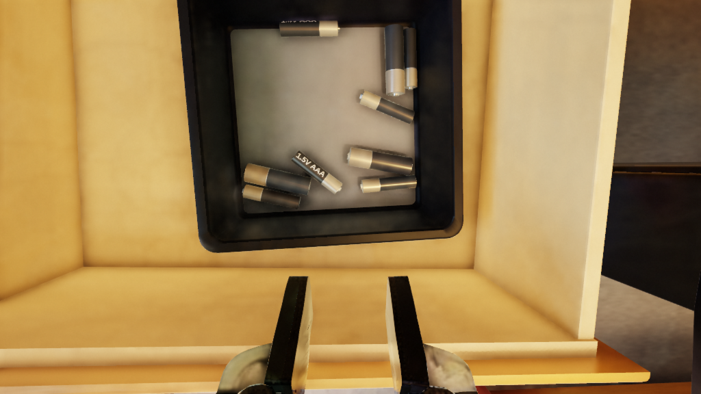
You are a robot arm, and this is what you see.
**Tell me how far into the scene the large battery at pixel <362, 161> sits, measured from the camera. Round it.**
Maybe 0.24 meters.

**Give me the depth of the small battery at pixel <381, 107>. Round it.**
The small battery at pixel <381, 107> sits about 0.25 meters away.

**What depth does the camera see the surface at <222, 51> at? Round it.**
0.23 meters from the camera.

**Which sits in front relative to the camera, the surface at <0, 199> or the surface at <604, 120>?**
Looks like the surface at <604, 120>.

